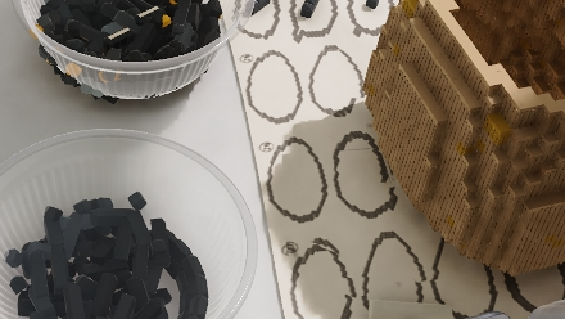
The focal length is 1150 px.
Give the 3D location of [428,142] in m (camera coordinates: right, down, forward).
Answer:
(0.075, -0.009, 0.599)

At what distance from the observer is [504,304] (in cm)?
62.4

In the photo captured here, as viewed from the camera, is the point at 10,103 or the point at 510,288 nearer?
the point at 510,288

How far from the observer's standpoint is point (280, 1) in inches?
30.23

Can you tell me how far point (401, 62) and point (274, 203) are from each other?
0.107m

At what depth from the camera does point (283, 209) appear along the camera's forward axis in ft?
2.135

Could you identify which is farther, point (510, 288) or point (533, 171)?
point (510, 288)

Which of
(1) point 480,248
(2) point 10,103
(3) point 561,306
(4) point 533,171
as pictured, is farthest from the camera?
(2) point 10,103

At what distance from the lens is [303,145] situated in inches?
26.93

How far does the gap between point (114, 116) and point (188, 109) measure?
0.045 meters

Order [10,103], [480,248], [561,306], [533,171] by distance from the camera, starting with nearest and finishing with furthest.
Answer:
[561,306], [533,171], [480,248], [10,103]

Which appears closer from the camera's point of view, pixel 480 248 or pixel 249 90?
pixel 480 248

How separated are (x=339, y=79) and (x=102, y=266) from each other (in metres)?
0.211

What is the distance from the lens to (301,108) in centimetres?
70.4

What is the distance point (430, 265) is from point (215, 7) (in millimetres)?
215

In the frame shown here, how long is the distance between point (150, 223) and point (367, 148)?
0.488 ft

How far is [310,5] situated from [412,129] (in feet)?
0.569

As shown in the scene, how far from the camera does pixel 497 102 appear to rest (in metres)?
0.561

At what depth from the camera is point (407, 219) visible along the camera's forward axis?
0.655 metres

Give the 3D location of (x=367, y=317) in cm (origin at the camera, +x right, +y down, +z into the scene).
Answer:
(4.5, 8.2, 60.9)

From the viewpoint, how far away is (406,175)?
2.076 feet

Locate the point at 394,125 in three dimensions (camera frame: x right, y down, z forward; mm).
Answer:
(61, -19, 632)

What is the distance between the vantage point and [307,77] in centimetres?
72.3
